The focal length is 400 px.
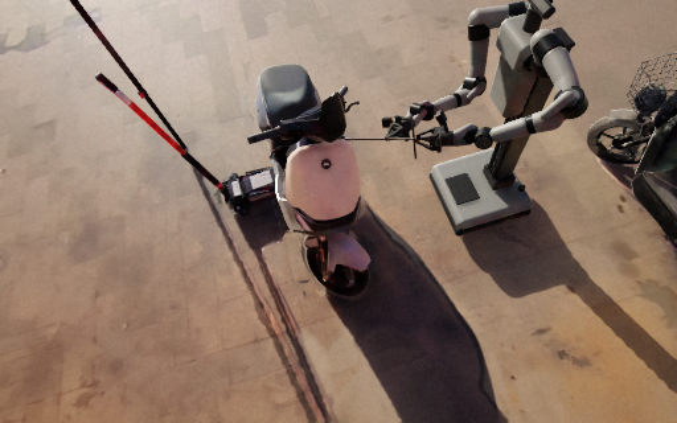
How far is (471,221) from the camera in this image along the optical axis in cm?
237.2

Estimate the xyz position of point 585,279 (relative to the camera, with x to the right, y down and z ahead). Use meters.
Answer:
(1.440, 0.398, 2.319)

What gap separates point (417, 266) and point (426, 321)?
0.344 meters

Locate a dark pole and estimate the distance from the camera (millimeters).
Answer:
(139, 86), 2562 millimeters

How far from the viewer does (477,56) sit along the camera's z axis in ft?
5.512

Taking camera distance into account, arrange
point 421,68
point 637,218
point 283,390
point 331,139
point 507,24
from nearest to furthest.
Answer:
point 507,24, point 331,139, point 283,390, point 637,218, point 421,68

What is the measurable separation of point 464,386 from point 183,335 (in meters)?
1.686

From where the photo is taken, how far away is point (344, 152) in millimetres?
1870

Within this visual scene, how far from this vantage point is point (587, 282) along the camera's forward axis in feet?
7.579

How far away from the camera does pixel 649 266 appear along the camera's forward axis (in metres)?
2.308

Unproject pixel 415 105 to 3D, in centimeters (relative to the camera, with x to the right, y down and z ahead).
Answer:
(31.6, -43.4, 162.0)

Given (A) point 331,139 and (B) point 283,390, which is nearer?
(A) point 331,139

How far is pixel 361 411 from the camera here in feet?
7.033

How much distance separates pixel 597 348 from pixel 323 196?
5.573ft

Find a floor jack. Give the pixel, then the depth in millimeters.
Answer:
[262, 181], 2758 millimeters

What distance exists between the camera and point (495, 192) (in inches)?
95.73

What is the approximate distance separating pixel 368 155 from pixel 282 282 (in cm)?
110.7

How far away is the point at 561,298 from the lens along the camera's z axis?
90.07 inches
